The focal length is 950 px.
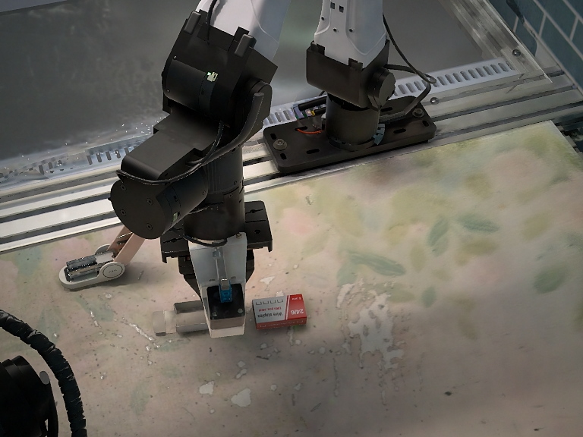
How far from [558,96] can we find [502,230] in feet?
0.811

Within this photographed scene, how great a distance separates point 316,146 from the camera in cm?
109.7

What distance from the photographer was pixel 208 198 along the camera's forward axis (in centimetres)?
82.4

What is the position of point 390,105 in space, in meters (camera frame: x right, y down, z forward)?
(0.120, -0.138, 1.149)

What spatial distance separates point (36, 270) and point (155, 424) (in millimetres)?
225

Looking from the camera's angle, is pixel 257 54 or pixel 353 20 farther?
pixel 353 20

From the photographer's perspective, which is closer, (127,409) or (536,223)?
(127,409)

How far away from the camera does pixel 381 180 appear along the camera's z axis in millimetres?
1085

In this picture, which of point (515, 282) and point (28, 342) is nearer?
point (28, 342)

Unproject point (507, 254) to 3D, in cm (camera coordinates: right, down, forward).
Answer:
(23.3, 3.9, 101.9)

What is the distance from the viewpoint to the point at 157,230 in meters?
0.761

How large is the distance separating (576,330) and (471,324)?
0.351 feet

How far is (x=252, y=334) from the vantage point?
37.01 inches

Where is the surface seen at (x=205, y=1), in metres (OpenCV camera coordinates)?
(-0.069, -0.174, 0.758)

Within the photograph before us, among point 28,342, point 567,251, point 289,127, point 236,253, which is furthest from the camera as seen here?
point 289,127

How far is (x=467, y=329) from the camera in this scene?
953 mm

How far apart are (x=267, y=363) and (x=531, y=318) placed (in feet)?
0.900

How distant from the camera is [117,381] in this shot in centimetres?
90.0

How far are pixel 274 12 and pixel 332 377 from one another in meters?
0.356

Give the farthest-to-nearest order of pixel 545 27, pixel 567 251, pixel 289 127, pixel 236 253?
1. pixel 545 27
2. pixel 289 127
3. pixel 567 251
4. pixel 236 253

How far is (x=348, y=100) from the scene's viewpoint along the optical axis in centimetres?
102.0

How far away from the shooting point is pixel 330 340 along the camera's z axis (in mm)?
939

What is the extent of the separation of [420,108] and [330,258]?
0.252 meters
